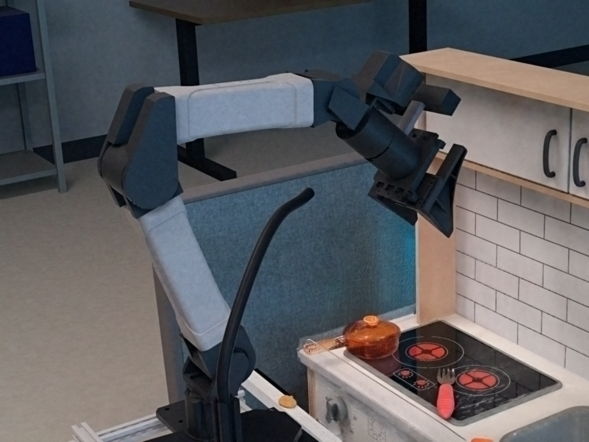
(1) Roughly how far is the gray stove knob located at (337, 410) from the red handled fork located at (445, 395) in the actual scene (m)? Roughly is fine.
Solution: ~0.2 metres
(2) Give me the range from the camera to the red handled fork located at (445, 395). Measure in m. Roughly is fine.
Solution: ~1.5 metres
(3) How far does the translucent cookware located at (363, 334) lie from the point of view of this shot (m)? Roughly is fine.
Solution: ~1.6 metres
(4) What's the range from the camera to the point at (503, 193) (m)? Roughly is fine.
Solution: ~1.6 metres
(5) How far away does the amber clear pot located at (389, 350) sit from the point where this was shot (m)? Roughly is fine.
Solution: ~1.6 metres
